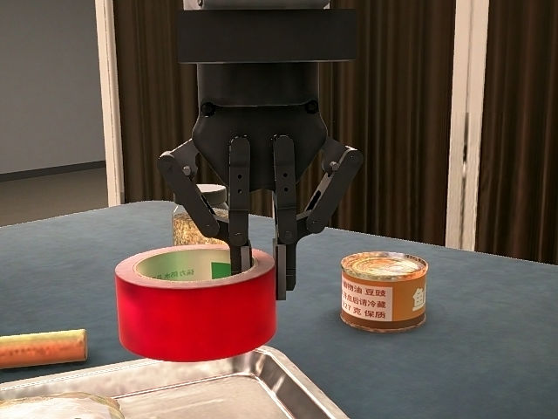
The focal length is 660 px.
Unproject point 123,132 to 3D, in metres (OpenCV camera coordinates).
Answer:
(-0.378, -0.188, 1.597)

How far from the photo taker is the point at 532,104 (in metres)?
1.225

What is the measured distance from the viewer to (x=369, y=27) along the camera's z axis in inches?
54.63

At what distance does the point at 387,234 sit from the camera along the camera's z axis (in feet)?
4.726

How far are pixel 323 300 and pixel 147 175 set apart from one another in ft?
3.286

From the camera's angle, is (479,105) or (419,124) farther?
(419,124)

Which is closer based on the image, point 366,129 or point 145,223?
point 145,223

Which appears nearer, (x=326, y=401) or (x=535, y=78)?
(x=326, y=401)

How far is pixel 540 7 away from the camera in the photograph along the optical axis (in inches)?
46.81

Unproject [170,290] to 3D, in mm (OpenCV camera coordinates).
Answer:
(-62, 46, 377)

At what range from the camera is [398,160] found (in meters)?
1.393

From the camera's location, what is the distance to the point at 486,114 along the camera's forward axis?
126.9 centimetres

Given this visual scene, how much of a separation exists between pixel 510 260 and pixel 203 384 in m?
0.489

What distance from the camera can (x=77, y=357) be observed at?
0.548 m

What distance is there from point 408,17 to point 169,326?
1099 millimetres

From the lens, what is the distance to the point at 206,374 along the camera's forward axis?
1.699 feet

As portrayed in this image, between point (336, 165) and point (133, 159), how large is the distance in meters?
1.263
